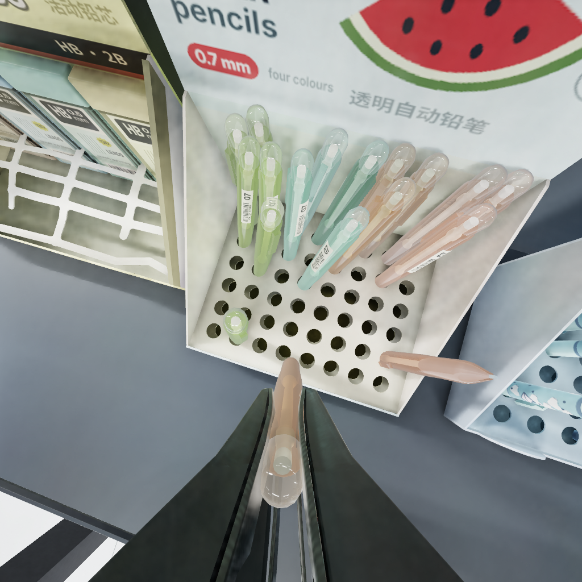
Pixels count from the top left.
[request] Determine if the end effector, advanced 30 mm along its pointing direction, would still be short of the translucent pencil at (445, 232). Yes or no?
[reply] yes
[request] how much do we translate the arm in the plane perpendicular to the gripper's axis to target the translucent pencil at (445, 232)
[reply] right 70 mm and up 34 mm
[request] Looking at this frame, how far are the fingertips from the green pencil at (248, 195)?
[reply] ~112 mm
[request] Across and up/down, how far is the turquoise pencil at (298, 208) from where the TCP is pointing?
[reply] right 5 mm and up 39 mm
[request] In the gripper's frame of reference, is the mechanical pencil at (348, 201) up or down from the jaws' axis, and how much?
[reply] up 42 mm
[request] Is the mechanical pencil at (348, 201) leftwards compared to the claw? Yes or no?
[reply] no
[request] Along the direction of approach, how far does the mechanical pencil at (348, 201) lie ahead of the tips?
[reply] ~99 mm
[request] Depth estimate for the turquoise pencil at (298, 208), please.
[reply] ~164 mm
